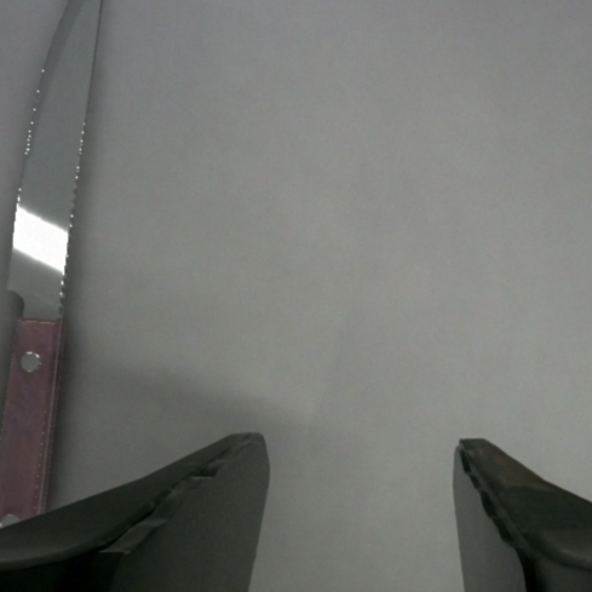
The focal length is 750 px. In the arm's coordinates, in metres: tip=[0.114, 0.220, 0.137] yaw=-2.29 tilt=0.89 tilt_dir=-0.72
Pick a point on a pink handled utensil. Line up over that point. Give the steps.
Pink handled utensil: pixel (47, 156)
Spot straight below the gripper: (371, 427)
Offset right in the picture: about -0.098 m
Offset up in the picture: about 0.080 m
Picture right, in the arm's axes = (cos(yaw), sin(yaw)) = (cos(-2.29), sin(-2.29)) = (-0.659, -0.752)
Picture up, in the arm's axes = (-sin(yaw), cos(yaw)) = (0.752, -0.659)
Move = offset right * picture right + offset up * picture up = -0.098 * (-0.659, -0.752) + 0.080 * (0.752, -0.659) = (0.125, 0.021) m
New position = tip + move = (0.114, 0.220) + (0.125, 0.021) = (0.239, 0.241) m
Length of the move = sqrt(0.125^2 + 0.021^2) = 0.127 m
Lined up before the move (within 0.02 m)? 0.127 >= 0.02, so no
